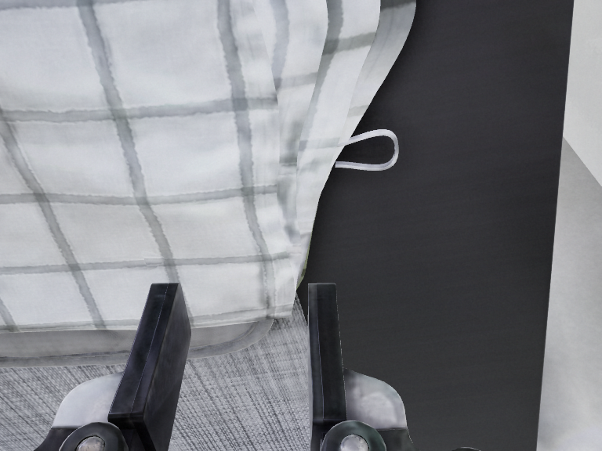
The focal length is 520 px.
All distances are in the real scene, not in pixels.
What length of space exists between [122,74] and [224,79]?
0.030 metres

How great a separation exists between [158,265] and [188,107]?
0.240 feet

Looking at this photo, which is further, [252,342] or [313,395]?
[252,342]

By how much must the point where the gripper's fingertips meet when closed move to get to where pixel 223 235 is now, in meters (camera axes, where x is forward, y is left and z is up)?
(0.061, 0.015, 0.017)

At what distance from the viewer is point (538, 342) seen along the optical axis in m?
0.268

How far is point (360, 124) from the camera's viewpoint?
0.611 ft

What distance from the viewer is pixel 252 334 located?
245mm

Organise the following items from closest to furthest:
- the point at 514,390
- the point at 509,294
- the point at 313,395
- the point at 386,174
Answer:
1. the point at 313,395
2. the point at 386,174
3. the point at 509,294
4. the point at 514,390

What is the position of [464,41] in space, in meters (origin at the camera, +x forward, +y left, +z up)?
(0.167, -0.053, 0.059)

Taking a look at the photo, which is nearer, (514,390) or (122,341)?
(122,341)

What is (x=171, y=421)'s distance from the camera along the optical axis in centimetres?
12.0

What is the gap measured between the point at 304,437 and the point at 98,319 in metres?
0.162

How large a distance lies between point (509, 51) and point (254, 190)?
3.82 inches

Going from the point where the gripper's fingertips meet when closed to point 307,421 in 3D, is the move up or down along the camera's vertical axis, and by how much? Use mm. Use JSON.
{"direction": "down", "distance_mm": 98}

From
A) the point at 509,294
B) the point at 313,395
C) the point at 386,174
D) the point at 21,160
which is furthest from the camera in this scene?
the point at 509,294

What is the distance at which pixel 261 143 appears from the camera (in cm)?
17.3

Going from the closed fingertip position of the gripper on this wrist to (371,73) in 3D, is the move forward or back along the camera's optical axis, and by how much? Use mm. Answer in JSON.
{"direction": "forward", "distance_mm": 26}

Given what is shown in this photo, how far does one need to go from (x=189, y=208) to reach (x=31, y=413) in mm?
203

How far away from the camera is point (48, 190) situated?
0.600 feet

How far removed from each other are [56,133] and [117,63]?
0.034m

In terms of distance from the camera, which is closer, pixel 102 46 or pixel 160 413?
pixel 160 413

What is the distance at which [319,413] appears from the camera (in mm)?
102

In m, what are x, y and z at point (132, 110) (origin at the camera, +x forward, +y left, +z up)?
(0.163, 0.053, 0.036)

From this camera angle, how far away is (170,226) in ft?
0.637

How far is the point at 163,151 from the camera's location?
17.3 centimetres

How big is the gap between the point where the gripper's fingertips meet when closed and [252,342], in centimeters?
11.7

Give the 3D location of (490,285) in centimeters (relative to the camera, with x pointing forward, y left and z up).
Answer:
(24.1, -8.8, -2.8)
